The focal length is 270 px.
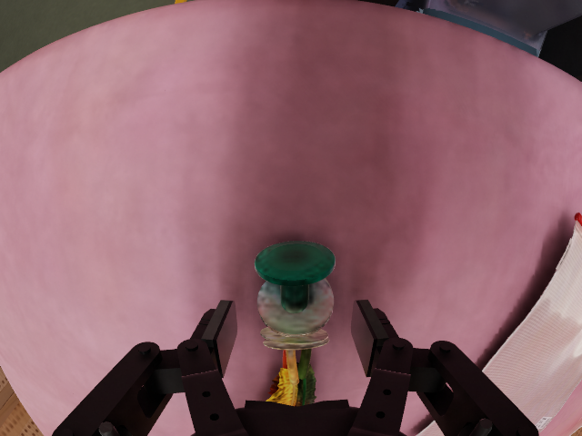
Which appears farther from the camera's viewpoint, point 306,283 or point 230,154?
point 230,154

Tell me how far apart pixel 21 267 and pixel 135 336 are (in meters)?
0.131

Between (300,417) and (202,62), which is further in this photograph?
(202,62)

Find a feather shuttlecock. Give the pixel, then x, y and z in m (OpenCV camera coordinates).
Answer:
[302, 307], at (0.005, 0.043, 0.126)

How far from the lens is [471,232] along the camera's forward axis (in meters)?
0.146

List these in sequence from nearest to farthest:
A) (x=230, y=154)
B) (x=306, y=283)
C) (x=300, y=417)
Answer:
(x=300, y=417) → (x=306, y=283) → (x=230, y=154)

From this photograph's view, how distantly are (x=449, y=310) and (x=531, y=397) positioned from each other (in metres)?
0.230

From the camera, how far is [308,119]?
5.30 inches

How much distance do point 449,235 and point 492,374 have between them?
5.78 inches

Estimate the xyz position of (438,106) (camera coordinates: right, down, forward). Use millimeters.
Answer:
(86, -65, 133)

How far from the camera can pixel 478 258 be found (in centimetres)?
15.0

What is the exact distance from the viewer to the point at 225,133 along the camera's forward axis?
0.445 ft

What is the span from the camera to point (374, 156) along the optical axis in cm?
13.8

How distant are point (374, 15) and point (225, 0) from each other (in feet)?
0.288

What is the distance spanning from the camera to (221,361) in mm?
101

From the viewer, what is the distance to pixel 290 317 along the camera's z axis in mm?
124

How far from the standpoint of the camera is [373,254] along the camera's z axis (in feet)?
0.485

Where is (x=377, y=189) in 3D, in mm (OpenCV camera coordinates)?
(47, -16, 141)
